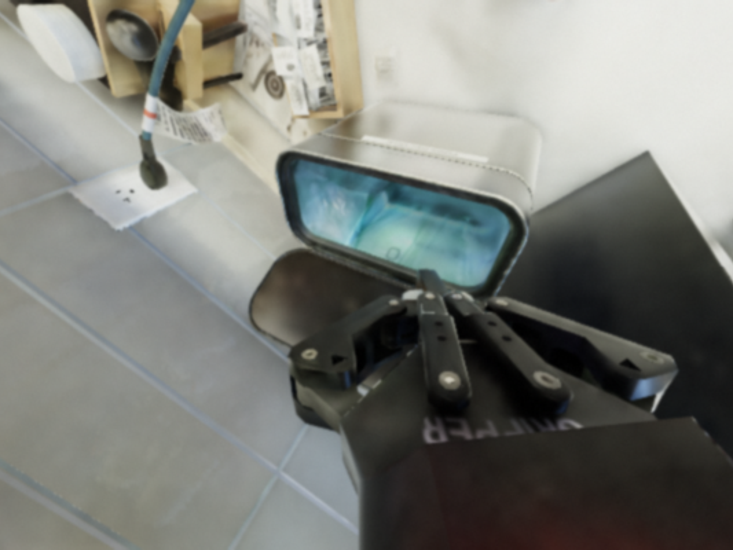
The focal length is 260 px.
The depth of the dark teal cable at pixel [176, 21] is 0.233 m.
Seen from the camera, the spot at pixel [493, 172] lies at a depth of 0.214 m.
Of the two, the spot at pixel [553, 154] and the spot at pixel [461, 176], the one nearest the camera is the spot at pixel [461, 176].
The camera's distance to the spot at pixel [388, 41] is greater than its distance to the spot at pixel [625, 307] by 0.148 m.
The estimated distance from the spot at pixel [625, 307] to the dark teal cable at pixel [176, 21] is 0.432 m.
Along the camera's viewing axis, the spot at pixel [289, 301] is 0.298 m out.
distance from the spot at pixel [234, 40] to the spot at pixel [289, 301] is roughly 0.443 m
